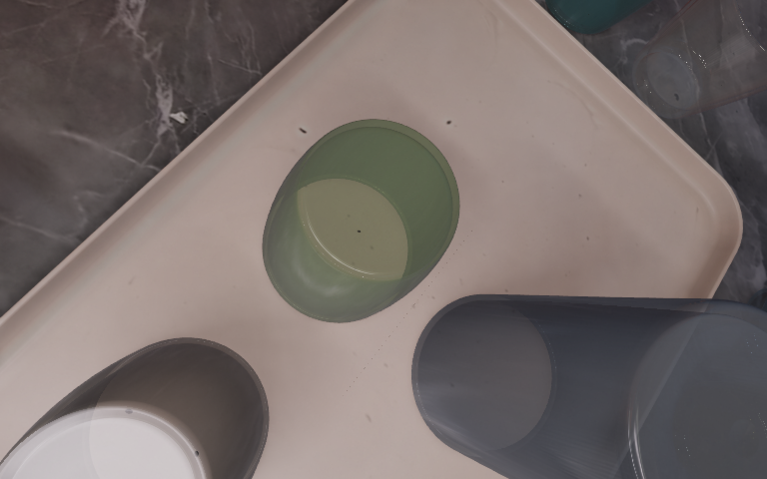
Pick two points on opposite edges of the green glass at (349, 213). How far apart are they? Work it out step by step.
True size ≈ 5.4 cm
Opposite edges: (297, 161), (419, 283)
Size in pixels = √((419 − 297)² + (283 − 161)²) = 173 px
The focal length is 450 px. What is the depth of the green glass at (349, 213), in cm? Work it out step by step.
Depth = focal length × true size / size in pixels = 450 × 5.4 / 173 = 14.0 cm
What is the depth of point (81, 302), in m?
0.20
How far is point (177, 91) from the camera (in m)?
0.23
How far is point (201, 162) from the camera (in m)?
0.22
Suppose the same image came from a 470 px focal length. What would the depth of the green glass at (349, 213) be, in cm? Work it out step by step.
Depth = focal length × true size / size in pixels = 470 × 5.4 / 173 = 14.7 cm
